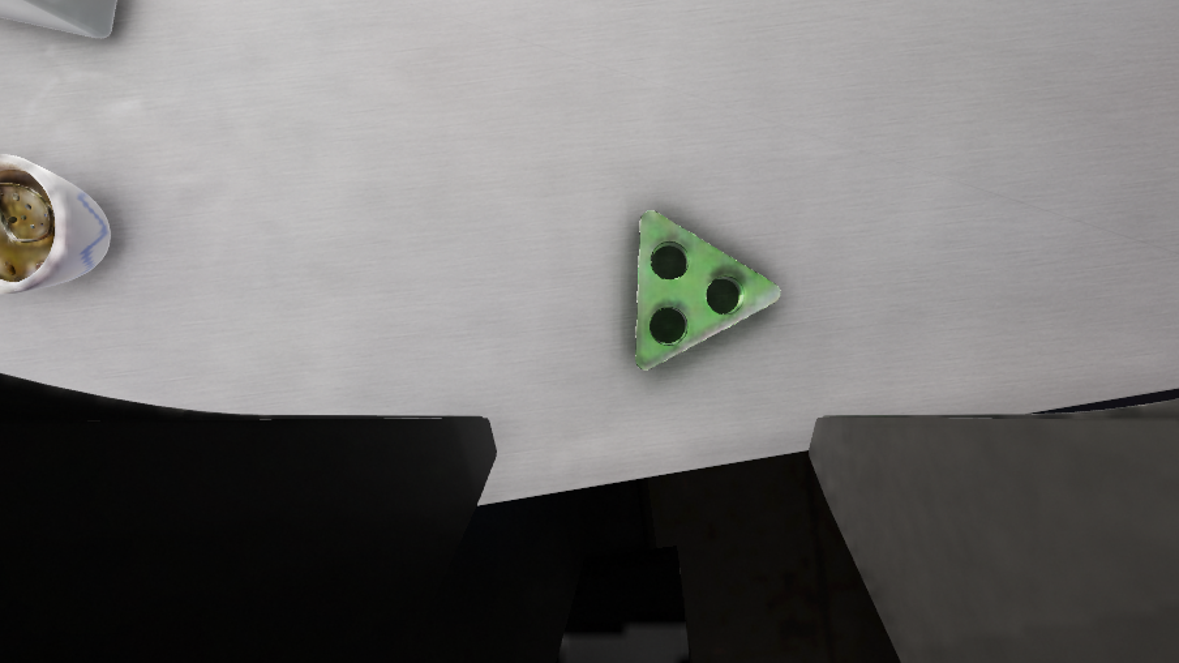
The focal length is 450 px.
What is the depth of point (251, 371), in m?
0.160
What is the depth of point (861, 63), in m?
0.158
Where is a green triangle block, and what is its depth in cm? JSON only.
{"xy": [699, 316], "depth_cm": 15.2}
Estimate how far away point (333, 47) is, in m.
0.157
